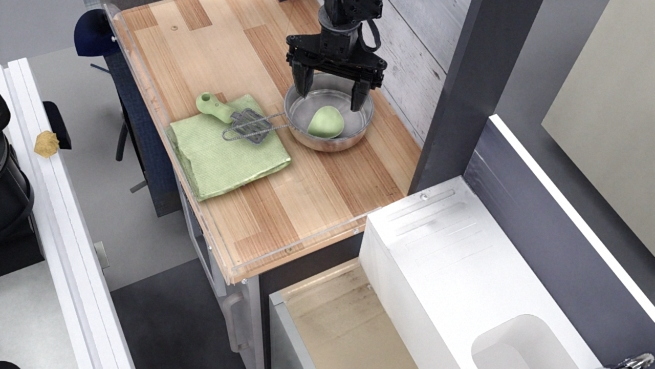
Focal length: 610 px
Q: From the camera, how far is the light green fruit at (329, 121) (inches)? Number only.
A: 25.6
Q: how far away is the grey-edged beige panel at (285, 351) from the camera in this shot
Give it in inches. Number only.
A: 27.1
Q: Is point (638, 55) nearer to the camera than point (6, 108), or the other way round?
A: point (6, 108)
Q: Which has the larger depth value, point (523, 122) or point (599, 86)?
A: point (523, 122)
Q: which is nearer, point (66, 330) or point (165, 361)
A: point (66, 330)
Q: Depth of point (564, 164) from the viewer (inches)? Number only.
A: 53.4
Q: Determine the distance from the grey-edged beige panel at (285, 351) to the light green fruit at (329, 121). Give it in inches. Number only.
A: 10.3
